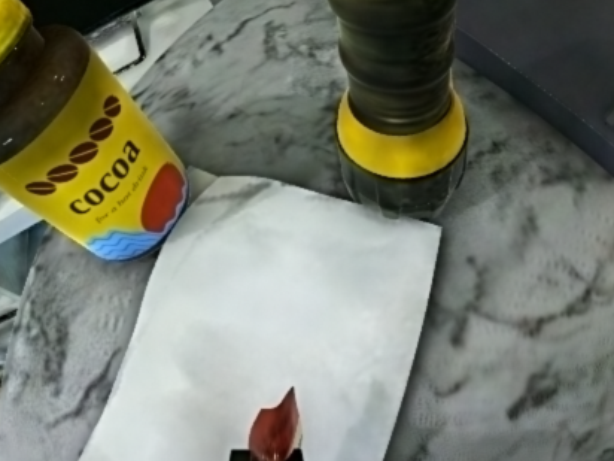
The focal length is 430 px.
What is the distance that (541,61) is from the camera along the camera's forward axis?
8.74 inches

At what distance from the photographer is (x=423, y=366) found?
187 millimetres

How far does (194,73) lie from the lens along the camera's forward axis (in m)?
0.309

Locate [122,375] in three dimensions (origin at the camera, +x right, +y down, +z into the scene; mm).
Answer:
(-97, 77, 202)

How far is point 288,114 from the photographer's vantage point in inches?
10.60

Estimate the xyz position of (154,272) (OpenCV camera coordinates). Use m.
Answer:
(-0.085, 0.023, 0.227)

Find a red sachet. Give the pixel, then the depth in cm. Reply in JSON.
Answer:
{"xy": [271, 451], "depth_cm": 12.7}

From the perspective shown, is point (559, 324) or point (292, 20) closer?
point (559, 324)

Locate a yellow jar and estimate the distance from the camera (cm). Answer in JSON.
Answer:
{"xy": [69, 112], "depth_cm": 14.9}

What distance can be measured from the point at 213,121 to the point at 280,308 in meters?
0.143

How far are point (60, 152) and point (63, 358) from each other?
5.55 inches

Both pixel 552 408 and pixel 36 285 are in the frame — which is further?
pixel 36 285

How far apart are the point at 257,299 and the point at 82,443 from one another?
0.441ft

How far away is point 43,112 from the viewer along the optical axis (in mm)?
139

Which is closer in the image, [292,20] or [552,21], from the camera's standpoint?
[552,21]

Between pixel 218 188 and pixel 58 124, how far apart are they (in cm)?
11.0

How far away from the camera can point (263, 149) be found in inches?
10.25

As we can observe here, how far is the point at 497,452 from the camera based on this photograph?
162 millimetres

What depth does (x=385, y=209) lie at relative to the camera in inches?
8.02
